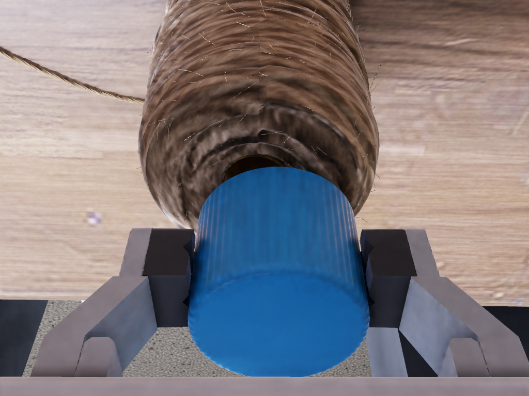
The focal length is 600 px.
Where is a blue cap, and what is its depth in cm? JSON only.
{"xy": [303, 269], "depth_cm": 12.2}
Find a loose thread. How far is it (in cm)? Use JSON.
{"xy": [12, 57], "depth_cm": 24.8}
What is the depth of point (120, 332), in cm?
12.6
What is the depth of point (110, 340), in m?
0.114
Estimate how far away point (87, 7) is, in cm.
23.7
